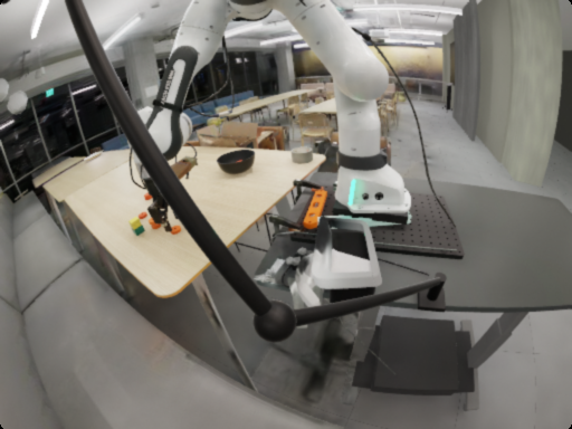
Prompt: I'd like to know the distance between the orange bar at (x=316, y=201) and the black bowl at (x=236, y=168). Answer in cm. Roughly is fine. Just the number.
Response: 41

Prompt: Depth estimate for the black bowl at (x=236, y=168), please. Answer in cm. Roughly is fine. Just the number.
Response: 97

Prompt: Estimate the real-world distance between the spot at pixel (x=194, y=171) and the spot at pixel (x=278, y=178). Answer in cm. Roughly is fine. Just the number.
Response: 47

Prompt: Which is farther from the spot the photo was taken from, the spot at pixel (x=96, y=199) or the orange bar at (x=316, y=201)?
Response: spot at pixel (x=96, y=199)

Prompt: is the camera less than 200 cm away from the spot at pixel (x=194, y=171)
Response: yes

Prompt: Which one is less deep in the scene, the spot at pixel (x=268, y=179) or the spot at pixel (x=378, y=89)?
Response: spot at pixel (x=378, y=89)

